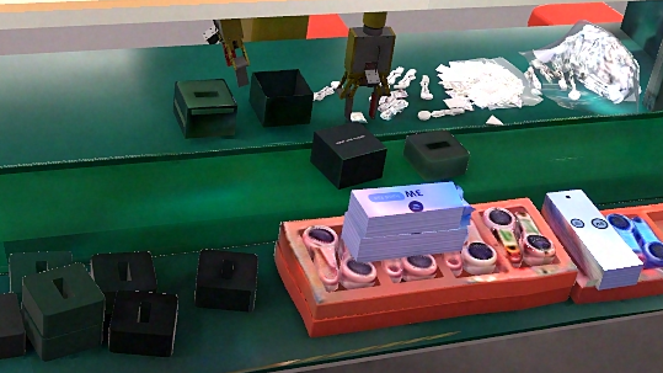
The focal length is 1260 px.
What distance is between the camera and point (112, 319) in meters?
2.085

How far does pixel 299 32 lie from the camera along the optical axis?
10.006 feet

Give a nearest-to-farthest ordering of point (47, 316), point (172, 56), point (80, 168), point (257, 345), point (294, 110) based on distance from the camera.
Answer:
1. point (47, 316)
2. point (257, 345)
3. point (80, 168)
4. point (294, 110)
5. point (172, 56)

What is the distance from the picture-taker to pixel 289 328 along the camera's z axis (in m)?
2.198

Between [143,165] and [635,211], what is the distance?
100.3cm

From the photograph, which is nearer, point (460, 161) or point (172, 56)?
point (460, 161)

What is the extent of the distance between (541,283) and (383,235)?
0.317 meters

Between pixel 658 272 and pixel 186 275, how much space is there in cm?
89.6

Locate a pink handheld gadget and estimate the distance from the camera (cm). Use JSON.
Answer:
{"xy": [321, 243], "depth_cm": 226.3}

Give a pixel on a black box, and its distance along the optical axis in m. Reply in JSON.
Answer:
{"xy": [361, 160], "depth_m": 2.543}

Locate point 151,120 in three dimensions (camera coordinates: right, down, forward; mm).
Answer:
(-375, -139, 2649)

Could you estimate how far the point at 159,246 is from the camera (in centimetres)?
233.4

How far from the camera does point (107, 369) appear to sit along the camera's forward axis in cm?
205.9

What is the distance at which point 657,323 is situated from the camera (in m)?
3.489

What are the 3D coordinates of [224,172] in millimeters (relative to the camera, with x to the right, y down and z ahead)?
(-216, -27, 2552)

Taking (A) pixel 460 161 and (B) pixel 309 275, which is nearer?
(B) pixel 309 275

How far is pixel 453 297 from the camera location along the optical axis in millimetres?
2245

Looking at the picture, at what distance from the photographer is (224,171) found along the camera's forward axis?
8.383 ft

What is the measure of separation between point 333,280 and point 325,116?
64.0 centimetres

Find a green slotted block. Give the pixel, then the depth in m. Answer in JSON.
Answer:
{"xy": [70, 310], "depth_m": 2.021}
